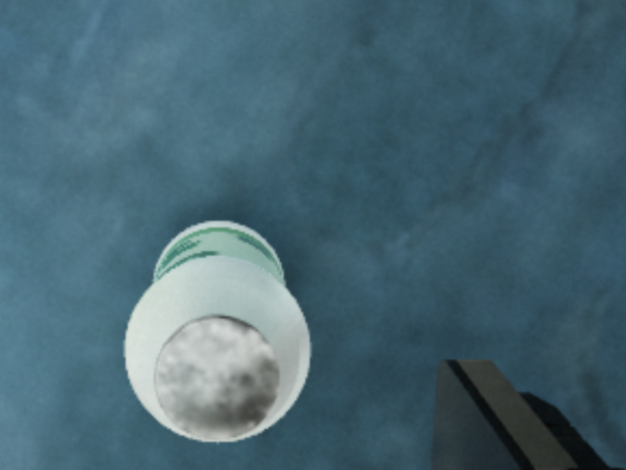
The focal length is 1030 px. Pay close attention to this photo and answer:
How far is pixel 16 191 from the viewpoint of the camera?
0.293 metres

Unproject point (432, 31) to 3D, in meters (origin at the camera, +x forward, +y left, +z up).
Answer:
(0.298, -0.034, 0.058)

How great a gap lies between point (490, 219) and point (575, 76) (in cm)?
4.7

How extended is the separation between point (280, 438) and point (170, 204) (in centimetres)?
7.7

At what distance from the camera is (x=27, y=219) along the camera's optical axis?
0.295 meters

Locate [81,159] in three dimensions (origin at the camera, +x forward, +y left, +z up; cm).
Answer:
(29.4, 6.7, 2.2)

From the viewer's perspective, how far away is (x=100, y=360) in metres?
0.302

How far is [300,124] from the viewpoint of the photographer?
0.978 ft

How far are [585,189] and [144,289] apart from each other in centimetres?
13.1

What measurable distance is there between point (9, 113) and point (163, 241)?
5.8 centimetres

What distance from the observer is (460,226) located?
0.306 m

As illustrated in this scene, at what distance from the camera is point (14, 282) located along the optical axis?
11.67 inches

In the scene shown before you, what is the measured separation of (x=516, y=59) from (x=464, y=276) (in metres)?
0.064

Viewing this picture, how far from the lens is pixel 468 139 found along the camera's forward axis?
0.994 ft

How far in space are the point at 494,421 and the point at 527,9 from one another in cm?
19.5

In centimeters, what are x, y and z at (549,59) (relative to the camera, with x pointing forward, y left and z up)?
(30.2, -6.7, 5.0)

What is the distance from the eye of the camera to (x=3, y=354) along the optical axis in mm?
299

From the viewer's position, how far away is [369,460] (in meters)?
0.313
